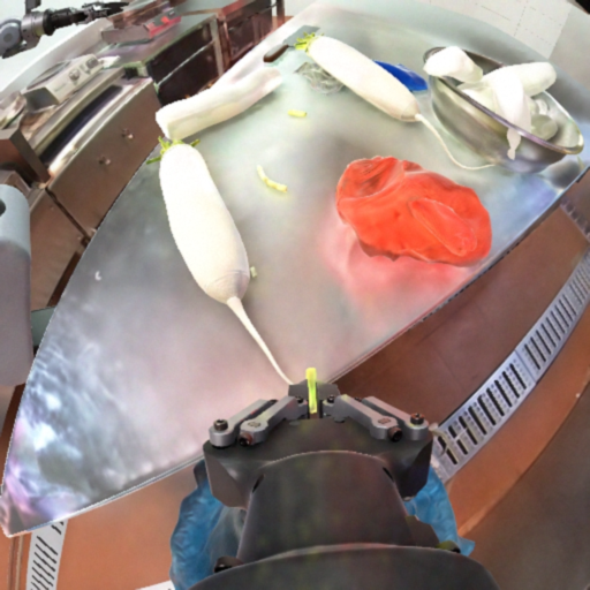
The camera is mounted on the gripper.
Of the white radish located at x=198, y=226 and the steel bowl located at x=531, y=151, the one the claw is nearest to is the white radish.
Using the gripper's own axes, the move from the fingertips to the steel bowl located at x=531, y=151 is 12.9 inches to the right, 10.6 inches up and 4.2 inches forward.
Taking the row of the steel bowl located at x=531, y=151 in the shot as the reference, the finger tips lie below it.
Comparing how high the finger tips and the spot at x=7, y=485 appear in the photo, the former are higher.
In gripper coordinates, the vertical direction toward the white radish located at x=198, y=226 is up.
